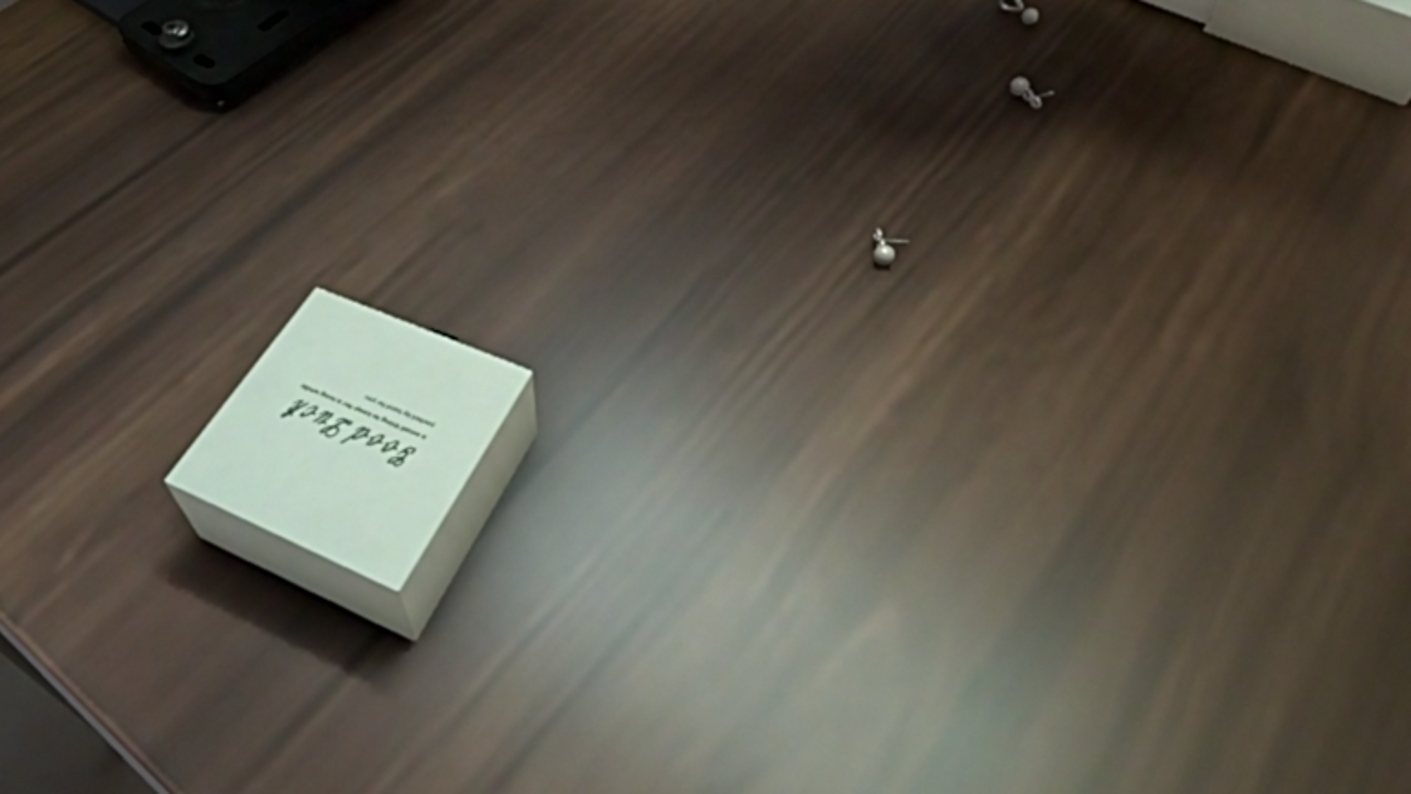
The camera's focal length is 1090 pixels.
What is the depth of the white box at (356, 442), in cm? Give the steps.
Actual span ≈ 8.3 cm
Edge pixels: (289, 579), (415, 326)
Span in the image = √((415 − 289)² + (579 − 326)²) = 283 px
Distance = focal length × actual span / span in the image = 1090 × 8.3 / 283 = 32.0 cm
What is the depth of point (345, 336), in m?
0.335
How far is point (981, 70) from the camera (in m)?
0.448
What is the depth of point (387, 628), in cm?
31.6
